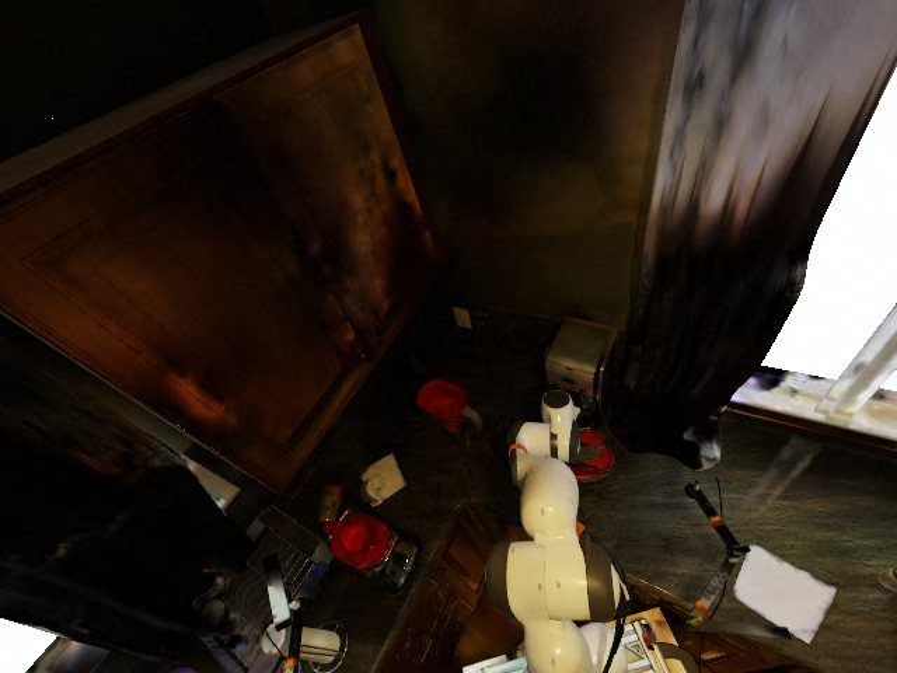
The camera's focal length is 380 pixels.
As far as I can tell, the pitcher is 145.2cm from the camera.
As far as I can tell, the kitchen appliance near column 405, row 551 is 118.9cm from the camera.
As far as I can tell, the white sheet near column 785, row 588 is 98.5cm from the camera.
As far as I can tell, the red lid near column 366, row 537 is 115.3cm from the camera.
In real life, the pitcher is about 28.4cm long.
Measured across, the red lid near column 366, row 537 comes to 18.0cm.
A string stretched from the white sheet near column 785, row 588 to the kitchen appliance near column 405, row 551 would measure 101.9cm.
